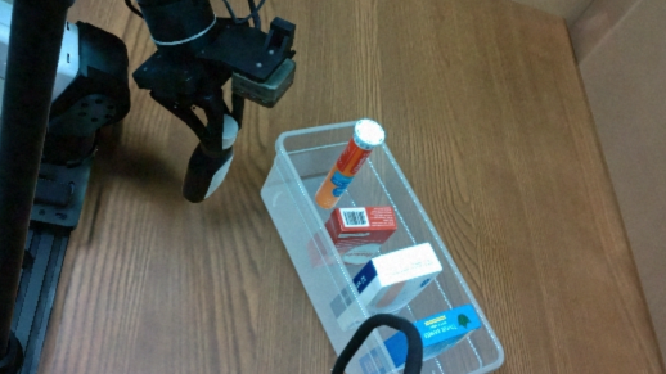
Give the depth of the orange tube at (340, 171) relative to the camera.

~887 mm

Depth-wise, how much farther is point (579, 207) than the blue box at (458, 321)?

~342 mm

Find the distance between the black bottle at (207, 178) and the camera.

~774 mm

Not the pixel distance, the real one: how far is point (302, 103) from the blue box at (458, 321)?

~388 mm

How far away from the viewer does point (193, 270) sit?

~833 mm

